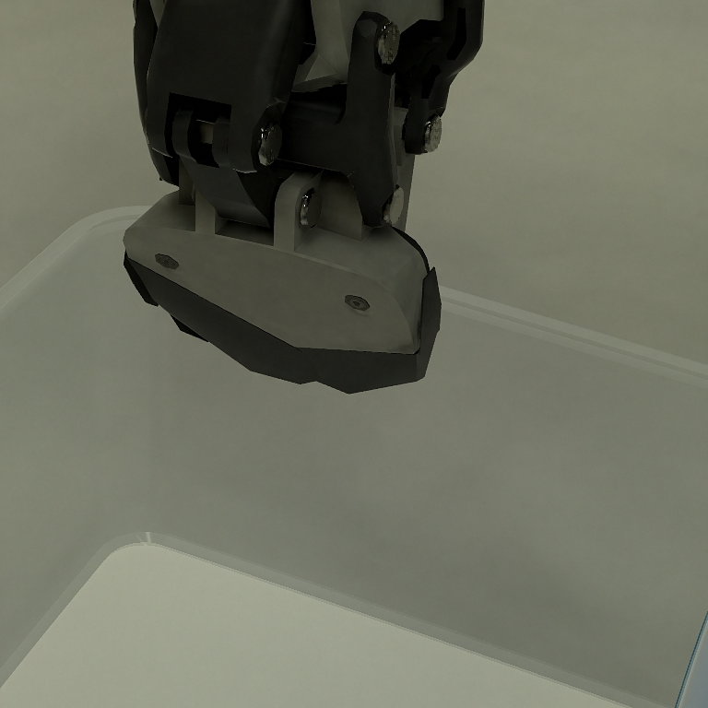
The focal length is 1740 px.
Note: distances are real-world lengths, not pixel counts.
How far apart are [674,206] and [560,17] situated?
0.140 meters

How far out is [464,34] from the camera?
1.127ft

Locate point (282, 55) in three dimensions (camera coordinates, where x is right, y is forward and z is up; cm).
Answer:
(-1.2, 29.0, 5.0)

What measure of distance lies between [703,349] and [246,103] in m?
0.241

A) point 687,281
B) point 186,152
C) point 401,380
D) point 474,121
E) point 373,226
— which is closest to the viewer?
point 186,152

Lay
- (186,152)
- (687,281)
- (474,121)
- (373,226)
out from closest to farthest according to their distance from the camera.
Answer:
(186,152) < (373,226) < (687,281) < (474,121)

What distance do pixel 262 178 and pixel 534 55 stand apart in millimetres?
353

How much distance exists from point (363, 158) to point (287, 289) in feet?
0.115

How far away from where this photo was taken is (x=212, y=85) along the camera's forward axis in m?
0.291

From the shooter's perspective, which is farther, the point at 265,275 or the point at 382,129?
the point at 265,275

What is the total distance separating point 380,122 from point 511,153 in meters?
0.282

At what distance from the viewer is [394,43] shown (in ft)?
0.985

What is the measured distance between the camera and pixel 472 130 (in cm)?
59.0

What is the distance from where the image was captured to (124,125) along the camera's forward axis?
0.568m

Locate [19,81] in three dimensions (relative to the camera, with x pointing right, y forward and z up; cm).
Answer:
(-11.3, 58.5, 9.2)

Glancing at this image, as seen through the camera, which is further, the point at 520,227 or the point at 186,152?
the point at 520,227

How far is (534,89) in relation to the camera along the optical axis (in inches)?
24.39

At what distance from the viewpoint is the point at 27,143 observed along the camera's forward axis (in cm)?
55.2

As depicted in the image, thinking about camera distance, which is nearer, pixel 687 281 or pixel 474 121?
pixel 687 281

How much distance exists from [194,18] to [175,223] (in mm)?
47

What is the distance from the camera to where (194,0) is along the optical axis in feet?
0.962

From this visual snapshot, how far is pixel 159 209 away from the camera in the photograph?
0.334 metres

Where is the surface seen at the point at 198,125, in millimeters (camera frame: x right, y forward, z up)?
(-27, 297, 39)
